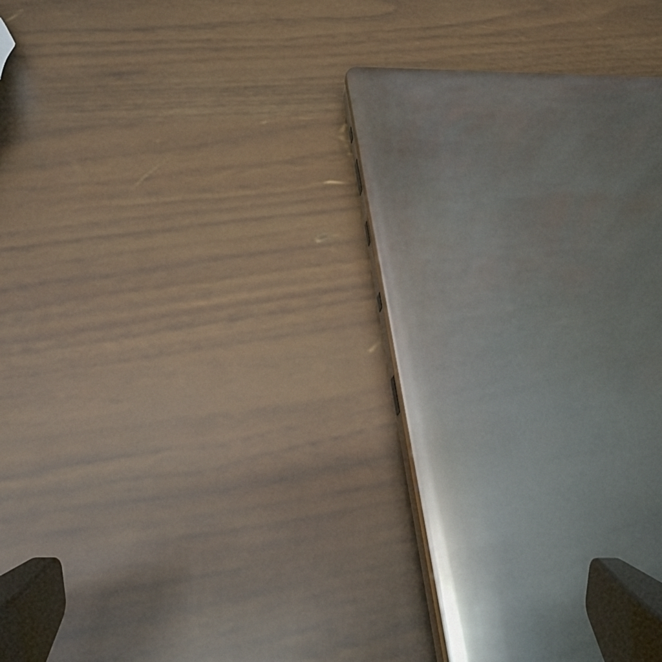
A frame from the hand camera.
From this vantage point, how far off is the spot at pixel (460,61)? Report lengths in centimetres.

25.8 centimetres

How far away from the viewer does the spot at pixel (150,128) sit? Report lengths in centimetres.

21.9 centimetres

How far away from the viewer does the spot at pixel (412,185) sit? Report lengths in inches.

8.0 inches

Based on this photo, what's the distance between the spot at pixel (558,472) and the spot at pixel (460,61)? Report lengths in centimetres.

17.6 centimetres

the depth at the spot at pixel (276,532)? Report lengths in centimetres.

16.8 centimetres

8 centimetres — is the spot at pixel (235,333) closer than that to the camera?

no

